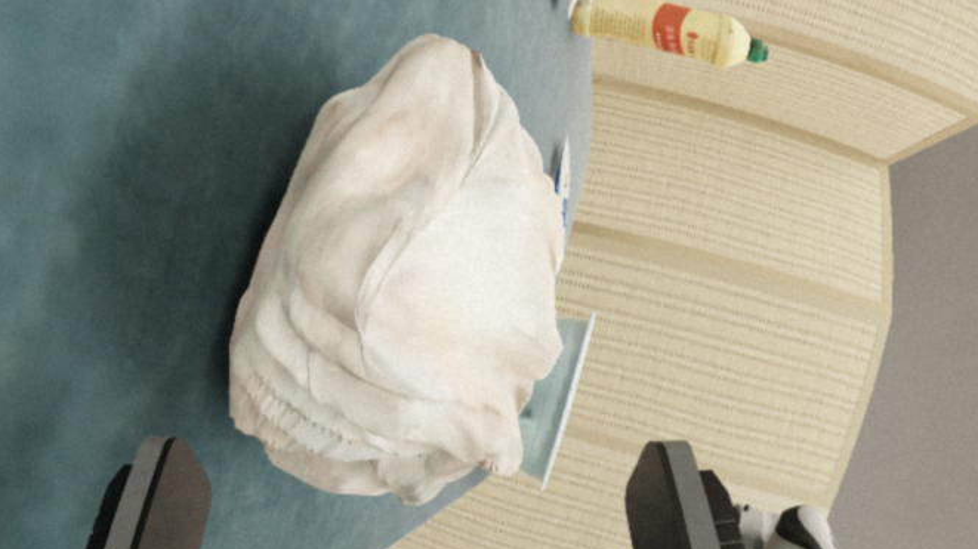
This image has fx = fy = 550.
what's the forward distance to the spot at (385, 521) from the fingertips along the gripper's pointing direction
About 4.7 inches.
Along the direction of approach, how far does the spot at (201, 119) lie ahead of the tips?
It's 2.6 inches.
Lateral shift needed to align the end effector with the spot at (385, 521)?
Roughly 1.5 inches left for the spot at (385, 521).
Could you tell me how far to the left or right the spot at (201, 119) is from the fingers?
For the spot at (201, 119): 2.2 inches left.
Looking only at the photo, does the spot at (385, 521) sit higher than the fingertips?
No.
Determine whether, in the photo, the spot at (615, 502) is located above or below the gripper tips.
In the photo, the spot at (615, 502) is below the gripper tips.
